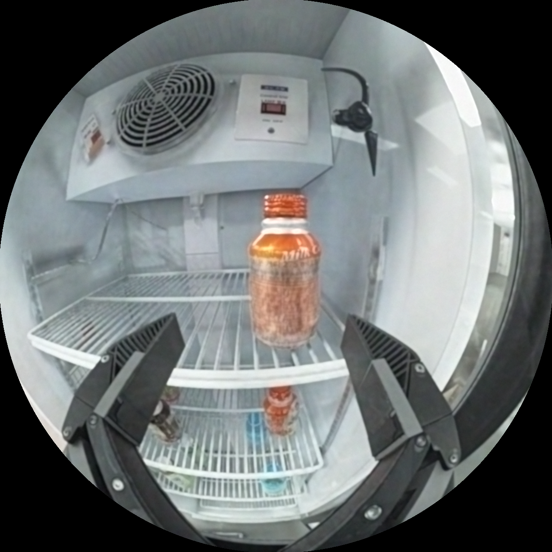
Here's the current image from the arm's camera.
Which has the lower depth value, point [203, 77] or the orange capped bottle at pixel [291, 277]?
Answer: Closer: the orange capped bottle at pixel [291, 277]
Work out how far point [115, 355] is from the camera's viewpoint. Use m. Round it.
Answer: About 0.06 m.
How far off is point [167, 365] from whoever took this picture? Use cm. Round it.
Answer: 8 cm.
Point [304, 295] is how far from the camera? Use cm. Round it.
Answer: Maybe 15 cm.
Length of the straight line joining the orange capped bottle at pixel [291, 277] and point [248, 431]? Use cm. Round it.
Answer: Best guess: 49 cm.
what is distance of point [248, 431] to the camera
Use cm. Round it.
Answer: It's 39 cm away.
